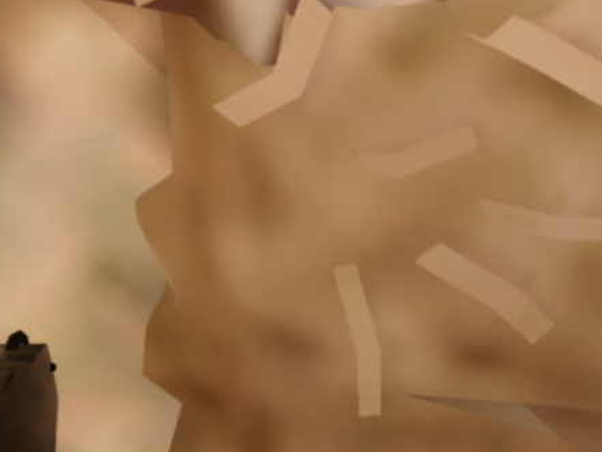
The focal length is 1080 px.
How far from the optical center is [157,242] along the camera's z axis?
0.103 metres

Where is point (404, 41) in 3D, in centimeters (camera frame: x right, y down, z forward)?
(0.8, -1.4, 8.3)

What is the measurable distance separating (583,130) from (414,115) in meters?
0.013

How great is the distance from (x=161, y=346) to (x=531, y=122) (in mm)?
43

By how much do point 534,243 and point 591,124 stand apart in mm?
11

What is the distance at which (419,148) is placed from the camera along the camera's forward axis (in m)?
0.086

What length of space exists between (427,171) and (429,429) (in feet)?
0.087

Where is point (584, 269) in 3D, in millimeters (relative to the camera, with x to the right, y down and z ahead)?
(23, 4, 91)

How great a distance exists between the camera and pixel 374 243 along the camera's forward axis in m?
0.092

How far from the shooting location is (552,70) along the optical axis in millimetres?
83

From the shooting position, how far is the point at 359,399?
3.82 inches

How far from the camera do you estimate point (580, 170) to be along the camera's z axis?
8.9cm

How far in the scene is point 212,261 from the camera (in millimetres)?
99

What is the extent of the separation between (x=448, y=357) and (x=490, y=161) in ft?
0.061

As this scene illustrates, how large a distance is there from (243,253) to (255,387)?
0.015 meters

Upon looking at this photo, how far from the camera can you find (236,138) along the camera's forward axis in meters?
0.091

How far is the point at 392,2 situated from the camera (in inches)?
3.23

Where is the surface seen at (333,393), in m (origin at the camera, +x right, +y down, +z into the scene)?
(0.003, 0.016, 0.100)
